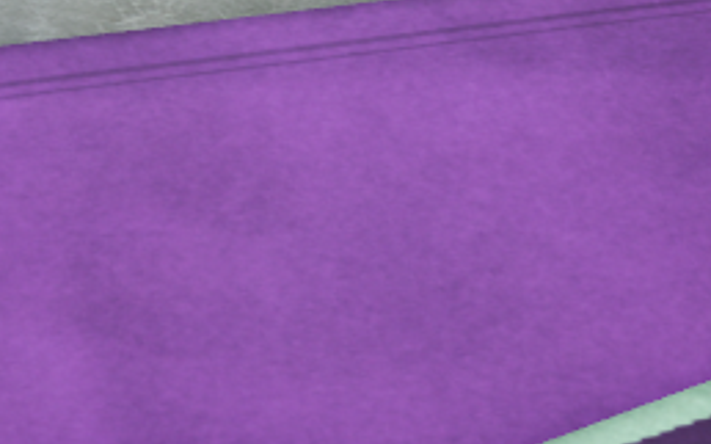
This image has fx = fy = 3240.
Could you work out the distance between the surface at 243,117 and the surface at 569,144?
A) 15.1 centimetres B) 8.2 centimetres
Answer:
B
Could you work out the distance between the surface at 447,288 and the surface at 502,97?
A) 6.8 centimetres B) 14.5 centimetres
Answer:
A
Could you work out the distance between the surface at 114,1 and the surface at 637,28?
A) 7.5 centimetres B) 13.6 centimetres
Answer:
B
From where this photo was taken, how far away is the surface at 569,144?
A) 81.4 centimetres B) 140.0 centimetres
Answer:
A
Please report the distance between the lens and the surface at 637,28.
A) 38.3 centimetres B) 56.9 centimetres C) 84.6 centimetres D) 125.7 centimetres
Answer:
C
